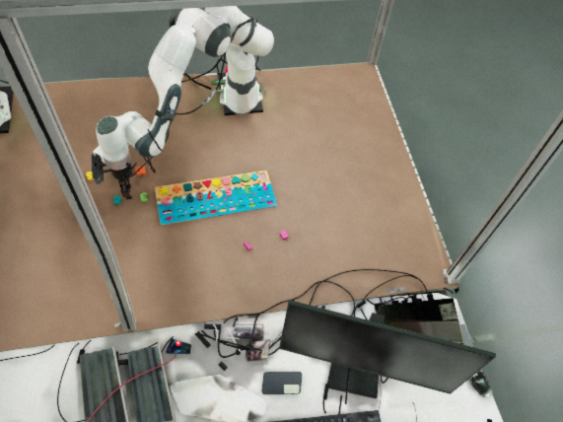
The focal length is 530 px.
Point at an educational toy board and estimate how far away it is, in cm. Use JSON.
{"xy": [213, 206], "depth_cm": 203.9}
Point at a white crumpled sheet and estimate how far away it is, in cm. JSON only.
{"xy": [213, 397], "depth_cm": 166.9}
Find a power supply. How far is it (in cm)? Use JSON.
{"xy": [155, 381], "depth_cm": 164.6}
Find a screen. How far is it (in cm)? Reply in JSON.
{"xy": [345, 343], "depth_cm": 147.0}
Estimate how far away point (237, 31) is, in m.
1.859
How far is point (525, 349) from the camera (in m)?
2.599
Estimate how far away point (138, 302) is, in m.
1.826
